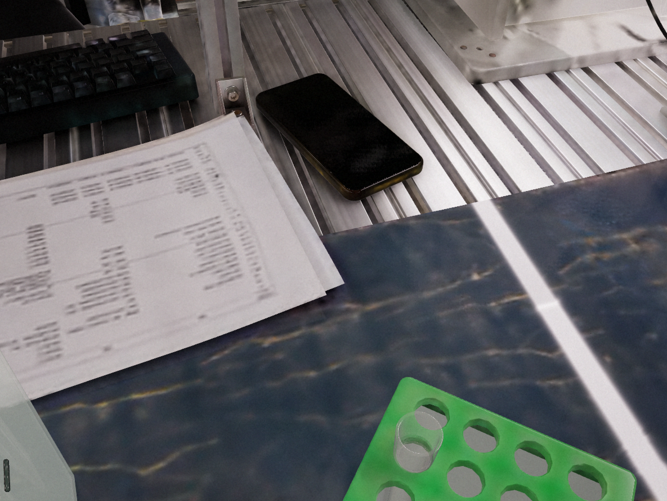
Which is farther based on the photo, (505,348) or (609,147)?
(609,147)

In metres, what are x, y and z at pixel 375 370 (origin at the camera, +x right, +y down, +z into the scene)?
(0.026, 0.075, 0.387)

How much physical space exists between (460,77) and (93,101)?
346 mm

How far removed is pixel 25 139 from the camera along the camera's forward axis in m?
0.542

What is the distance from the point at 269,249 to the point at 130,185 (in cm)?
13.9

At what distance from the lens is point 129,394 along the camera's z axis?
0.373 meters

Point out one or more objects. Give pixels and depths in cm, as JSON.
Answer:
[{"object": "black keyboard", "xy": [90, 89], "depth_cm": 54.3}, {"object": "black phone", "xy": [388, 159], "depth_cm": 51.1}, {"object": "white printed papers", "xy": [68, 244], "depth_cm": 45.0}]

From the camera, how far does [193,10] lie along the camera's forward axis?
0.705 metres

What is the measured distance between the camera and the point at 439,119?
572mm

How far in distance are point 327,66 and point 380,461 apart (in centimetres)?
49.6

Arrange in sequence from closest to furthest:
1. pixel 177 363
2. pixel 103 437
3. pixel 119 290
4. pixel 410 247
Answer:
pixel 103 437, pixel 177 363, pixel 119 290, pixel 410 247

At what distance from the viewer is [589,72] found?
640 millimetres

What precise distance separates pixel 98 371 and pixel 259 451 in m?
0.112

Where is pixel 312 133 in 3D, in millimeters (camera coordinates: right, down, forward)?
(-18, -100, 532)

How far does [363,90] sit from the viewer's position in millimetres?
601

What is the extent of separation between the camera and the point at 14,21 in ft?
3.827

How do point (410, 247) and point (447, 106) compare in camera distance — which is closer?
point (410, 247)

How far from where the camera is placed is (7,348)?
1.267 ft
